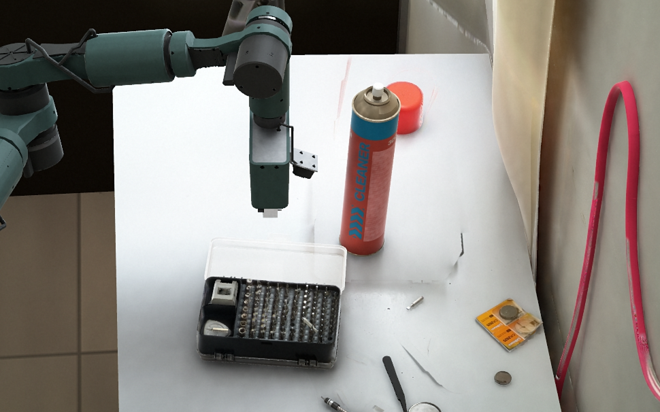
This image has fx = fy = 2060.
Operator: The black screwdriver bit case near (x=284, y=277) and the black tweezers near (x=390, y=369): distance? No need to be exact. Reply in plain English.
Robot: Measured point to point, the black screwdriver bit case near (x=284, y=277) and the black tweezers near (x=390, y=369) are 0.2 metres apart.
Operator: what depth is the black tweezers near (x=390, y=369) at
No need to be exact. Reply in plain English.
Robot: Measured from the camera, the black tweezers near (x=390, y=369) is 2.4 metres away.
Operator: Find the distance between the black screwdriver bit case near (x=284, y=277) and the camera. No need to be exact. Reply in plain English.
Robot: The camera sees the black screwdriver bit case near (x=284, y=277) at a depth of 2.5 metres.
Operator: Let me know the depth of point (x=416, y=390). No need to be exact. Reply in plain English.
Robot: The distance between the lens and point (x=416, y=390) is 2.4 metres.
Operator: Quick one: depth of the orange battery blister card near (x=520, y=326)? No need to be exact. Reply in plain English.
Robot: From the viewpoint of this photo, the orange battery blister card near (x=520, y=326) is 2.4 metres away.
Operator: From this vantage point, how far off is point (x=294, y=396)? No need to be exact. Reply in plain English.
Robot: Along the camera's viewing axis, point (x=294, y=396) is 2.3 metres out.
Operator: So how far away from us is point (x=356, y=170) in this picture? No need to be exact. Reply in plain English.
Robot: In this image, the depth of point (x=356, y=170) is roughly 2.4 metres.
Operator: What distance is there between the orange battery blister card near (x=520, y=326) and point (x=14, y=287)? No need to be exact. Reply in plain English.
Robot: The real-world distance between the orange battery blister card near (x=520, y=326) and point (x=14, y=287) is approximately 1.3 metres.
